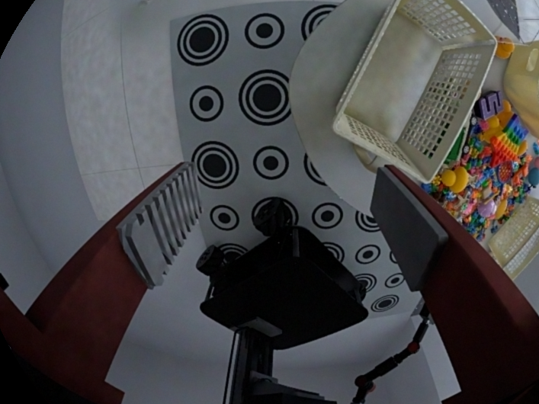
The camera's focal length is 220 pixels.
Query: State the distance between the gripper fingertips and the yellow rubber duck seen at 452,180.
Result: I'd put it at 38.8 cm.
Query: gripper to the cream mesh basket seen at 403,43: go left or go right?
Result: Looks like right.
Query: the point at 361,155 less than 50 cm from the end effector fingertips
Result: yep
Query: I need to know which of the point at 457,156 and the purple number toy seen at 492,98 is closer to the gripper fingertips.
Result: It's the point at 457,156.
Query: sideways and vertical correction to aim the gripper at the point at 423,91?
Result: 21.4 cm right and 4.7 cm up should do it.
Query: How far does the cream mesh basket seen at 403,43 lie from the point of view of this shot?
Result: Around 25.5 cm.
Query: How far does the arm still need to advance before the fingertips are even with the point at 423,91?
Result: The point at 423,91 is 26.2 cm ahead.
